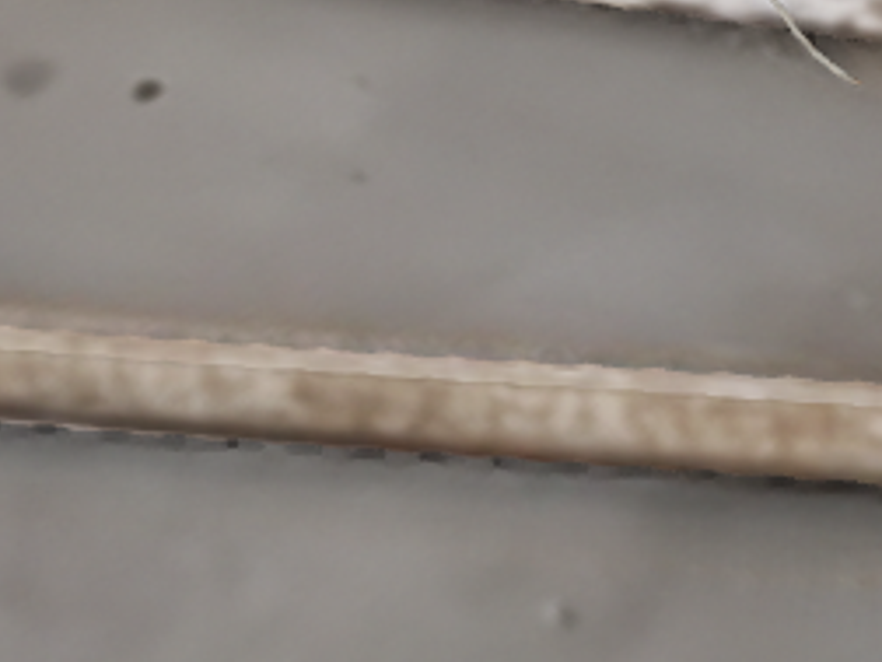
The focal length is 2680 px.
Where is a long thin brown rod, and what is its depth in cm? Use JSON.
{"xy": [813, 436], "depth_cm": 48.1}
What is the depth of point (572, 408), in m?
0.487
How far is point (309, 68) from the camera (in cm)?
57.8
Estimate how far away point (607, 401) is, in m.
0.487
